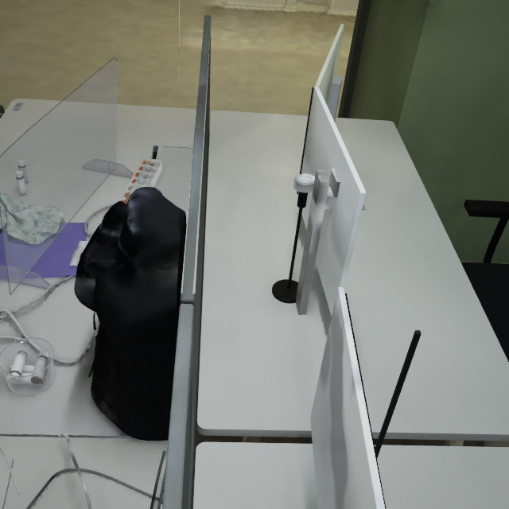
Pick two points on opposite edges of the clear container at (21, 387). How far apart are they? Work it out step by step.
Real span ≈ 12.8 cm
Edges: (27, 337), (27, 394)
Apparent span = 394 - 337 = 57 px
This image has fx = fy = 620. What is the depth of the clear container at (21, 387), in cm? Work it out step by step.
Distance = focal length × real span / apparent span = 620 × 12.8 / 57 = 139.2 cm
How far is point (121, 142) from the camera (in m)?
2.28
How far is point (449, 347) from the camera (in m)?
1.57
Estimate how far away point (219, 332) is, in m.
1.55
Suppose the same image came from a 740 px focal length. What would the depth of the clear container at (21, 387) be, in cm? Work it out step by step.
Distance = focal length × real span / apparent span = 740 × 12.8 / 57 = 166.2 cm
